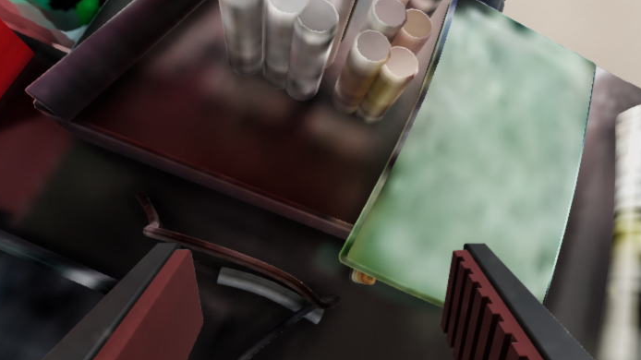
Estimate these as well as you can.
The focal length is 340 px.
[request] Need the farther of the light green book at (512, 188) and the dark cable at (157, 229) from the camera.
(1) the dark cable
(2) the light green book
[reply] (2) the light green book
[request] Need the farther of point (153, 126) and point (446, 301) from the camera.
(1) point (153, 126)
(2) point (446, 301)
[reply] (1) point (153, 126)
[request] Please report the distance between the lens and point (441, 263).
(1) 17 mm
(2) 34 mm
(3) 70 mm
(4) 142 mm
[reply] (4) 142 mm
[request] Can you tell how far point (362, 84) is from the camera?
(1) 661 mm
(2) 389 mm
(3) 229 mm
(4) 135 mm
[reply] (4) 135 mm
